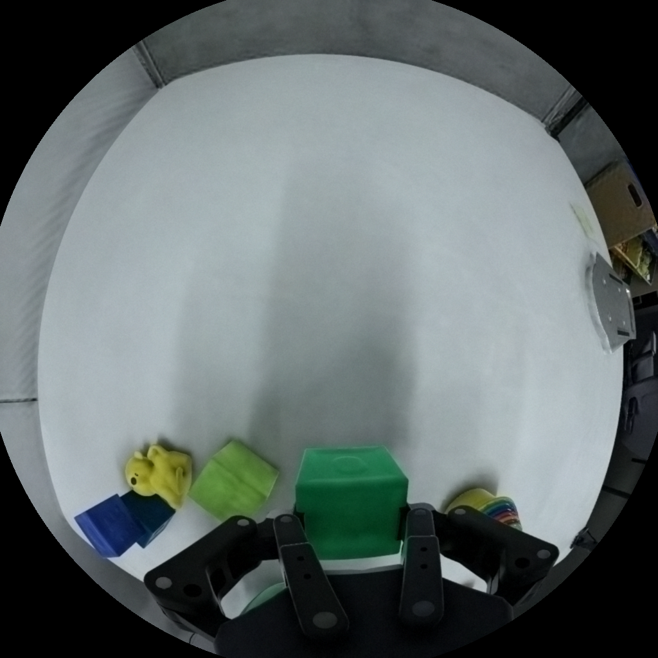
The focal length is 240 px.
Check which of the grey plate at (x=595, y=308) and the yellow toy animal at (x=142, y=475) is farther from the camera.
That's the grey plate.
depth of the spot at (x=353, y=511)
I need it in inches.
4 inches or so.
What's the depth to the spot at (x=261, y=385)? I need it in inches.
Roughly 8 inches from the viewpoint.
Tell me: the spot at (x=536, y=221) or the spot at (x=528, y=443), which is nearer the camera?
The spot at (x=528, y=443), by the look of it.
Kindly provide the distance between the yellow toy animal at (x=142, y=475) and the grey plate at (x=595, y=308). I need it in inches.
Approximately 26 inches.
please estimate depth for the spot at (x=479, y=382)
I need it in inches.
Depth: 8 inches.
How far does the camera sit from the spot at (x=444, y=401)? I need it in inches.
Close to 8 inches.
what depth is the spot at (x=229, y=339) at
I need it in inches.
Around 8 inches.
